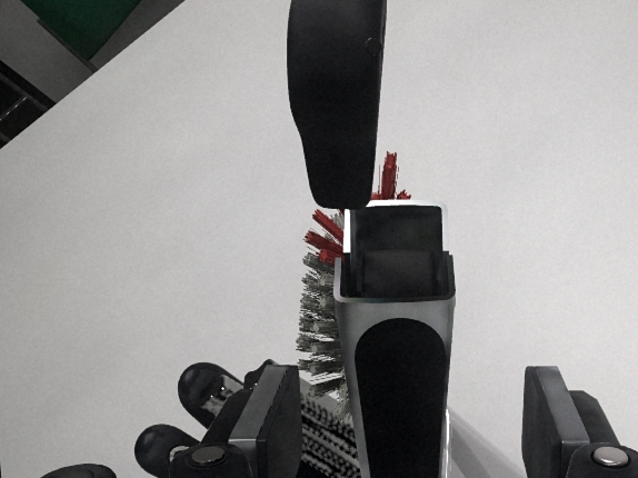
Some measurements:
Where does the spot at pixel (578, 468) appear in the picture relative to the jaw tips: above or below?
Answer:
In the picture, the spot at pixel (578, 468) is below the jaw tips.
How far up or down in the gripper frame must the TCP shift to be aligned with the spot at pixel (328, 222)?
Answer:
Nudge it 22mm up.
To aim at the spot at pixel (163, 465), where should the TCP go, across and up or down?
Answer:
Slide 91mm left and 66mm down.
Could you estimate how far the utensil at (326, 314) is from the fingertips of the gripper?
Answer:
The utensil at (326, 314) is 98mm away.
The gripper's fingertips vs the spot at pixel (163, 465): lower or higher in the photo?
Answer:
In the photo, the gripper's fingertips appear higher than the spot at pixel (163, 465).
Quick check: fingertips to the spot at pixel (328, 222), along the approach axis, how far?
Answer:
100mm or so.
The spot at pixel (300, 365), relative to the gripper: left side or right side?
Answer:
Pretty sure it's left.
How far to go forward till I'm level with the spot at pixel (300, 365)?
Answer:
Looks like 96mm.
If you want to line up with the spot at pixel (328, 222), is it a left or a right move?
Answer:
That's left.
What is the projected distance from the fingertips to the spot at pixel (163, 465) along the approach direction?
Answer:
Approx. 92mm.
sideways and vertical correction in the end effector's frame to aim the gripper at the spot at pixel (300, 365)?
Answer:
Move the gripper 40mm left and 29mm down.
